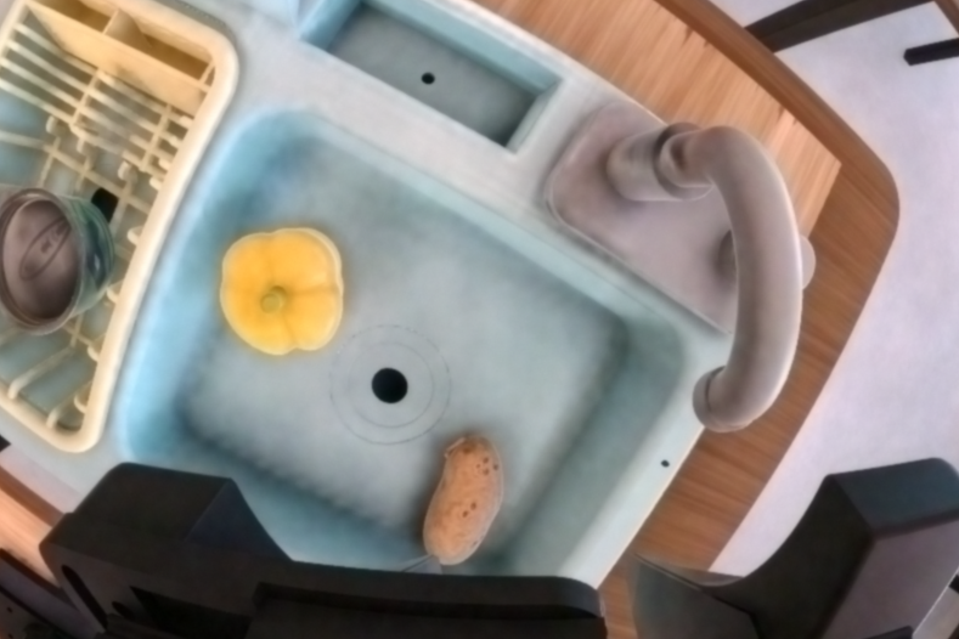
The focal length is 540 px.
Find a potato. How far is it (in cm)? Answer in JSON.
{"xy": [475, 461], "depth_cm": 23.7}
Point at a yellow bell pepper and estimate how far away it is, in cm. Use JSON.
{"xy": [305, 288], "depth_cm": 18.4}
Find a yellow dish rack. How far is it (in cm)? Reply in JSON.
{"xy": [127, 34], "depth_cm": 15.5}
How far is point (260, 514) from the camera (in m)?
0.212
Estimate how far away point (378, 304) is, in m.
0.244
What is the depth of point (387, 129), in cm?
18.0
